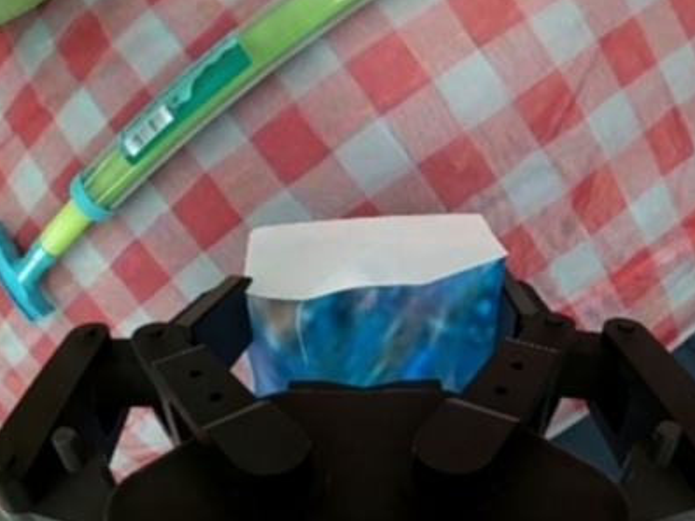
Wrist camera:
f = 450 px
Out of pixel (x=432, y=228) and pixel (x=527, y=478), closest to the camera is pixel (x=527, y=478).
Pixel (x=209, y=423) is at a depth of 68 millimetres.
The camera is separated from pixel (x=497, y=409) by 69 millimetres.
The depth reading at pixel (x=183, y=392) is 76 millimetres.
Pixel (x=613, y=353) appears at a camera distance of 92 millimetres.
